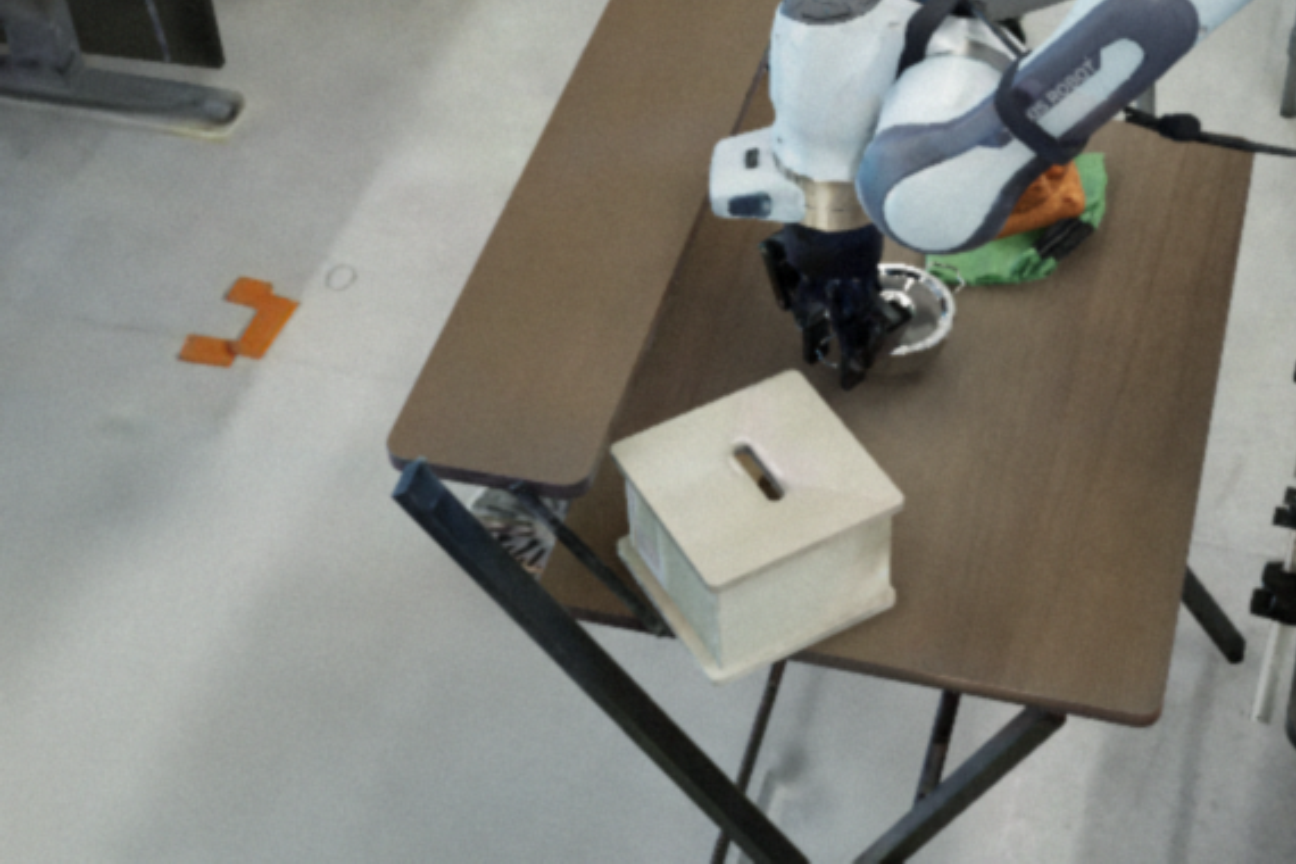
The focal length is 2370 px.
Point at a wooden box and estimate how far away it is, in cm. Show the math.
Position in the image: (717, 546)
Edges: (704, 406), (816, 643)
Span in the image = √((816 - 704)² + (643 - 406)²) = 262 px
Real span ≈ 18.2 cm
Depth = focal length · real span / span in the image = 2370 · 18.2 / 262 = 164.6 cm
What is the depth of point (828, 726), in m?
2.46
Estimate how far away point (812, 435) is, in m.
1.64
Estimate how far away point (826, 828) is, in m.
2.37
